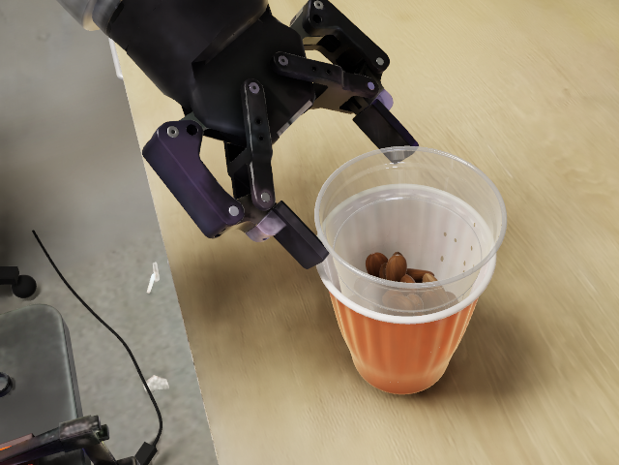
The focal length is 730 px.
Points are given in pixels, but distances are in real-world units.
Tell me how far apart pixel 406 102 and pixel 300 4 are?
20.1cm

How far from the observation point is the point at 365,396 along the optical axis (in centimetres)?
46.5

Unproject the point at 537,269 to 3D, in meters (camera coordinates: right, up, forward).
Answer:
(0.164, -0.027, 0.522)

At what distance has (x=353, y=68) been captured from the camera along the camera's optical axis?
43.9 centimetres

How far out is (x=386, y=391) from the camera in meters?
0.462

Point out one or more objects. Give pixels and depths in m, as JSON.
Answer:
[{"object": "orange cup", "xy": [393, 346], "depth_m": 0.400}]

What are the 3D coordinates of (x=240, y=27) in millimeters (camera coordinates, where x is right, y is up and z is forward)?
(-34, 102, 361)

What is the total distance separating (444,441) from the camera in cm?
44.1

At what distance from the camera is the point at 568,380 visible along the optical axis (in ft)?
1.517

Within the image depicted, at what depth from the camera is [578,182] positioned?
576mm

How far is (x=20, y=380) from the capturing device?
68.7cm

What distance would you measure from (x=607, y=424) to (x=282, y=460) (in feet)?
0.651

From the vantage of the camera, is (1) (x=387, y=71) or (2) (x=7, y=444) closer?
(2) (x=7, y=444)

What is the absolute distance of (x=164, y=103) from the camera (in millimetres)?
683

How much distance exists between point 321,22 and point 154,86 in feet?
1.093

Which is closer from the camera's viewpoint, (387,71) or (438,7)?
(387,71)

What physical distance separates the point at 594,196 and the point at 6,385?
548mm

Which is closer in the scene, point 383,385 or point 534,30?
point 383,385
